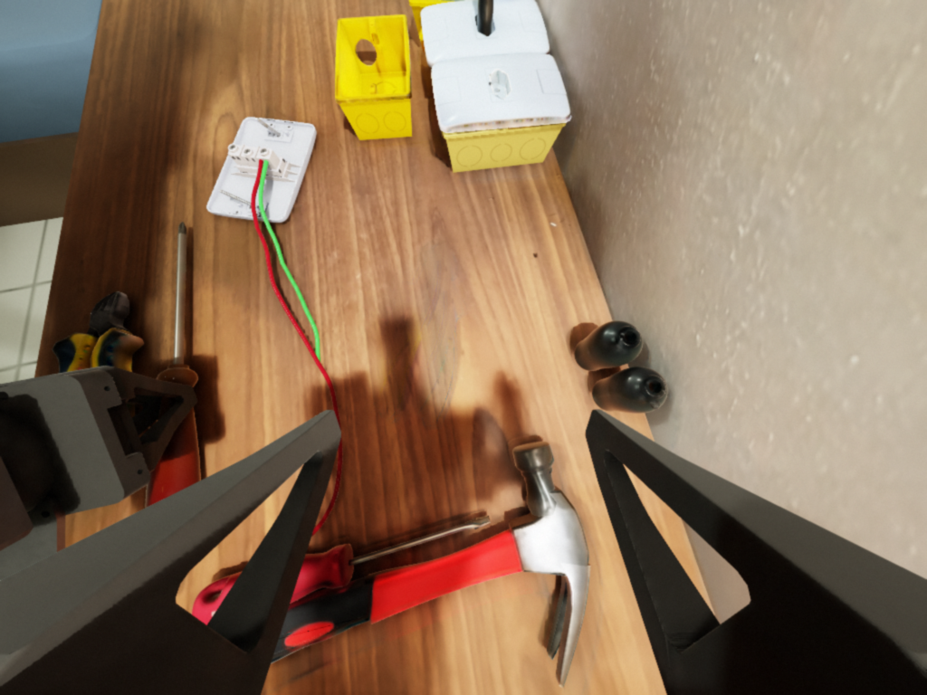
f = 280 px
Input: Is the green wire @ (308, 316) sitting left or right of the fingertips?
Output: left
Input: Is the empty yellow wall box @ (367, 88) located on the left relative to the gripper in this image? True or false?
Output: true
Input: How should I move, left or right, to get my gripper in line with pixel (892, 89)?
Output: right
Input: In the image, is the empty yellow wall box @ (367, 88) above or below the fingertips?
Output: above
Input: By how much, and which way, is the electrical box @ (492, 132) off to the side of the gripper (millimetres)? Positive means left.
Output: -26
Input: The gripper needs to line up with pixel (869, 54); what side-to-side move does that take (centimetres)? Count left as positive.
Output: -13.4
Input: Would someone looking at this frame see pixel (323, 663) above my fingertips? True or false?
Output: false
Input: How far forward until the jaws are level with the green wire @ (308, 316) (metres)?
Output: 0.149
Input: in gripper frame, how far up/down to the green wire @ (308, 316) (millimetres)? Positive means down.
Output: 23
